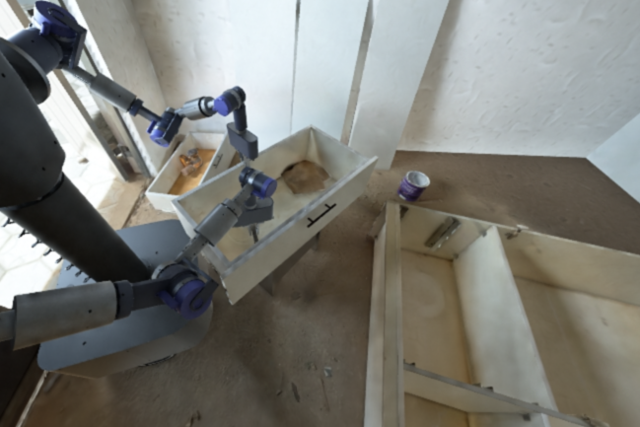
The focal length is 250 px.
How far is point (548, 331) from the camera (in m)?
1.379
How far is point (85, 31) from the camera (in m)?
0.755
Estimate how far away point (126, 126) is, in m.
1.684
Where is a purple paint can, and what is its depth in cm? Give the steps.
Location: (413, 180)
Endpoints: (403, 199), (421, 172)
Size in pixels = √((421 − 403)² + (199 − 172)²) = 32 px
True size ≈ 24.8 cm
Distance = focal length × true size ÷ size in pixels = 250 × 24.8 ÷ 32 = 193.8 cm
